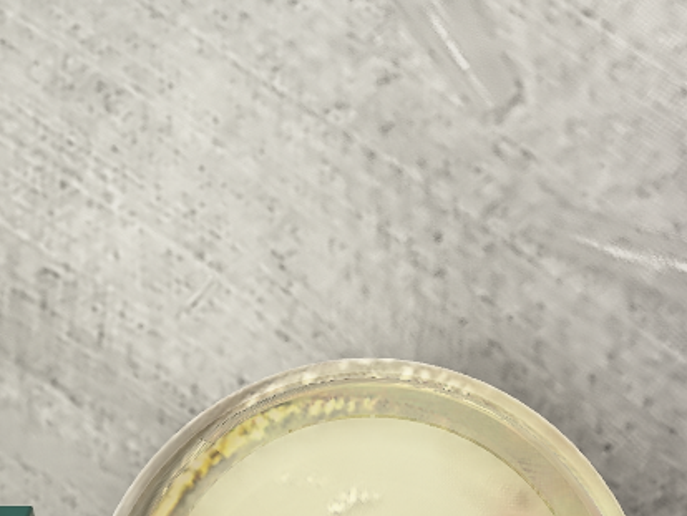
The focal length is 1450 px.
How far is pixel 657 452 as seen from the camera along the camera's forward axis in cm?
20.2

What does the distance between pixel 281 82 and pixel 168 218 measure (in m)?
0.03

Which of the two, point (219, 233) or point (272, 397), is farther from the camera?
point (219, 233)

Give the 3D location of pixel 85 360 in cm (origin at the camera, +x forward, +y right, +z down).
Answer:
(20.7, -3.7, 1.5)

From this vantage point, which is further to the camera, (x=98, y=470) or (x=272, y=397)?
(x=98, y=470)

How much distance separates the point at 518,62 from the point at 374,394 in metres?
0.07

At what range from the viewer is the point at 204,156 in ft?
0.69

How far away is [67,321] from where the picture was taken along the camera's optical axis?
20.9cm

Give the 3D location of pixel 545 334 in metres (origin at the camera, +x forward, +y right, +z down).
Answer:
(0.205, 0.029, 0.011)

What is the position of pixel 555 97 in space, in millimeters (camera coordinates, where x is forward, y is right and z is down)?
(210, 31, -23)

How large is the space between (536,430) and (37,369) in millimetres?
81

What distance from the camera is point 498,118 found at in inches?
8.27

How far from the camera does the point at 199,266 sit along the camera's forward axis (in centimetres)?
20.9

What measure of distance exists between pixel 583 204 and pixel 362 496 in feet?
0.21

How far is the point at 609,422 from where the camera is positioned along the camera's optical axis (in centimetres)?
20.3

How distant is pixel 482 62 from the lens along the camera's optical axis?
0.21 metres

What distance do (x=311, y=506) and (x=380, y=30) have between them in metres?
0.08

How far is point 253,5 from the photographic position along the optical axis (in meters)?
0.21

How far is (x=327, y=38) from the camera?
213mm

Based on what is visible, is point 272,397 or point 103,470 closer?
point 272,397

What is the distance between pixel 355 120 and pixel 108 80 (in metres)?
0.04
